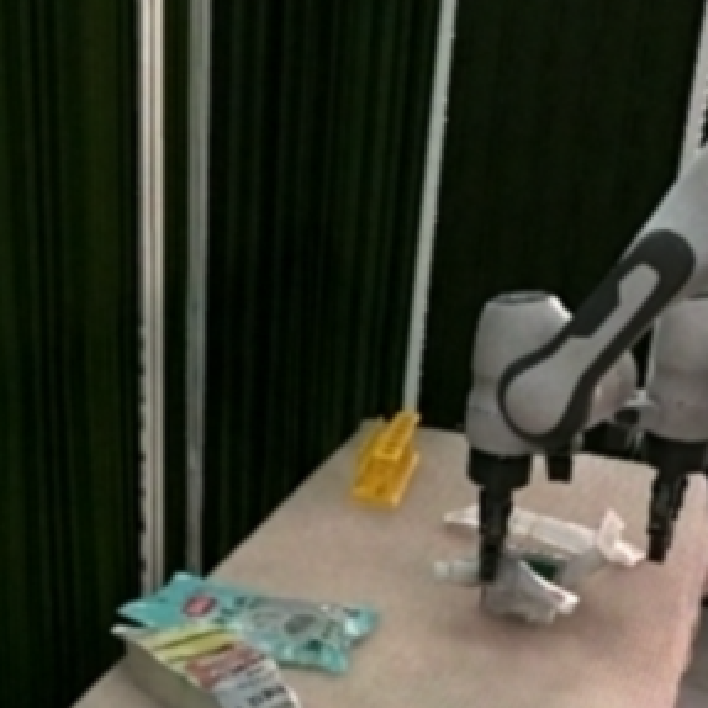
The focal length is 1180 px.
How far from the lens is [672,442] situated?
146.3 centimetres

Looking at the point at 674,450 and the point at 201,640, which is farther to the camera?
the point at 674,450

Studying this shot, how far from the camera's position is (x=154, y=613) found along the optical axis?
144.3 cm

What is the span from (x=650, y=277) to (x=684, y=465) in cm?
38.3

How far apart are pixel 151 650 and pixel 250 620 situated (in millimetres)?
191

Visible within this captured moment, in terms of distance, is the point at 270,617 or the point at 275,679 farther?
the point at 270,617

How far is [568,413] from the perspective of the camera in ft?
3.995

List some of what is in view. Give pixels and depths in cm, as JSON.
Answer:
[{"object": "yellow test tube rack", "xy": [381, 452], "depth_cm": 187.6}, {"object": "white tube", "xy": [519, 578], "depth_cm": 143.6}]

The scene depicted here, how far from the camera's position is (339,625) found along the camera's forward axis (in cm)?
146.0

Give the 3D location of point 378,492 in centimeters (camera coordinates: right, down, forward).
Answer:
(3.9, 22.0, 188.2)

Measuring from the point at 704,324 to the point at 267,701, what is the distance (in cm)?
65.8

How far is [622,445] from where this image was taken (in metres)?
1.479

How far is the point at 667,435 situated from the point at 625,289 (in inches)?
13.38

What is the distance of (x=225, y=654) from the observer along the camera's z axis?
128.2 cm

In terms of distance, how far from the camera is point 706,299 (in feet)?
4.624

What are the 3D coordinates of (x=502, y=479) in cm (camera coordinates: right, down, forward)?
(16.9, 14.6, 138.1)

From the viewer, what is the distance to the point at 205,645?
4.255ft
